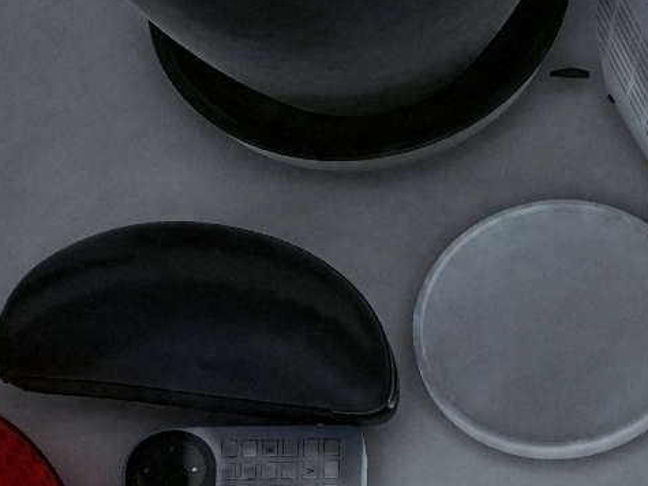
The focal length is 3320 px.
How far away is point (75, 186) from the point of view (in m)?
1.40

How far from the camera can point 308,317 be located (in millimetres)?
1261

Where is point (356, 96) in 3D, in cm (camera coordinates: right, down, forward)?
(1.3, -5.9, 133.1)

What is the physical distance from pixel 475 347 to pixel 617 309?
0.191 ft

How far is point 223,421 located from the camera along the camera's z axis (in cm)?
132.3

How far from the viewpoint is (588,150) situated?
136.7 centimetres

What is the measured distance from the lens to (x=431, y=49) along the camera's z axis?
50.96 inches

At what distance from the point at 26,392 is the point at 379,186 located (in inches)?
6.64

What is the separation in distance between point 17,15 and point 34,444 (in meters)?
0.24

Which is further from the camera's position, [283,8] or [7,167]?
[7,167]

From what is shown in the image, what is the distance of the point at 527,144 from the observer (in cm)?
137.3

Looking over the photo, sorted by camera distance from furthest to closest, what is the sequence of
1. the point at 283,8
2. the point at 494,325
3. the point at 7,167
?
the point at 7,167, the point at 494,325, the point at 283,8

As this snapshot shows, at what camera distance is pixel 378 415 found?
1283 mm

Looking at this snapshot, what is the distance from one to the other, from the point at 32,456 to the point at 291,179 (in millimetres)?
171

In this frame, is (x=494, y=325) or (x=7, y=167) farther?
(x=7, y=167)

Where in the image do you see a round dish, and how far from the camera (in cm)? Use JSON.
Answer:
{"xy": [545, 358], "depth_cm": 130.7}

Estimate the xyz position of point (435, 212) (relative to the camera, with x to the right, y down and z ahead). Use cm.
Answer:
(4.6, -1.3, 136.2)

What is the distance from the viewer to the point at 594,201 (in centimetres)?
135.3
